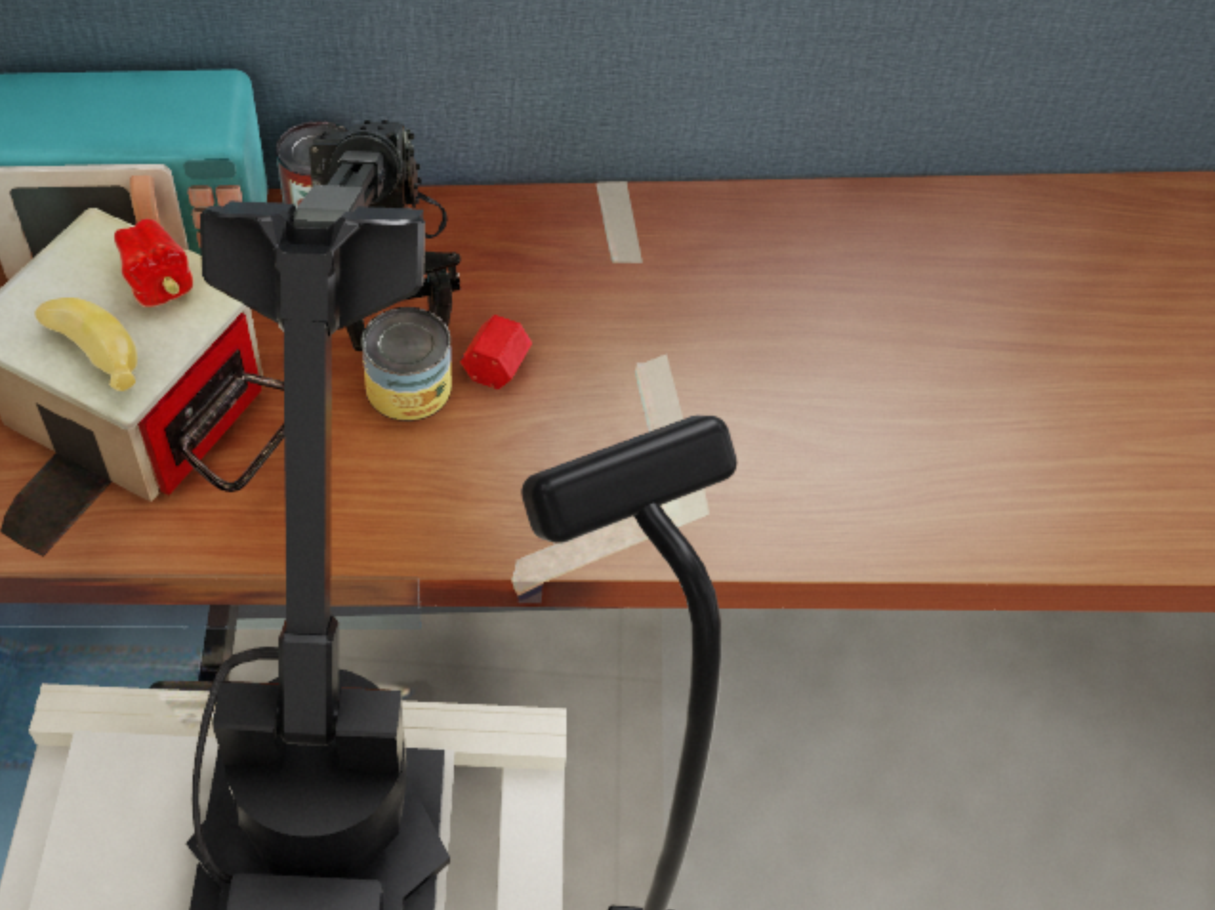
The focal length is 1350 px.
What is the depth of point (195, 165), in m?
1.011
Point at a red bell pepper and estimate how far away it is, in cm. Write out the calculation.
Position in the image: (153, 248)
Opposite edges: (122, 273), (184, 249)
Apparent size = √((184 − 122)² + (273 − 249)²) = 66 px
True size ≈ 4.5 cm
Depth = focal length × true size ÷ apparent size = 1350 × 4.5 ÷ 66 = 92.0 cm
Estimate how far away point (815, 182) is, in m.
1.193
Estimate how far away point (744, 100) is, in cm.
112.5
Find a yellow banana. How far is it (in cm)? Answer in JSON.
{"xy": [121, 351], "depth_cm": 89.0}
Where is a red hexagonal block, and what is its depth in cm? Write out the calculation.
Position in the image: (510, 340)
Opposite edges: (478, 383), (514, 320)
Apparent size = √((514 − 478)² + (383 − 320)²) = 73 px
True size ≈ 5.5 cm
Depth = focal length × true size ÷ apparent size = 1350 × 5.5 ÷ 73 = 101.7 cm
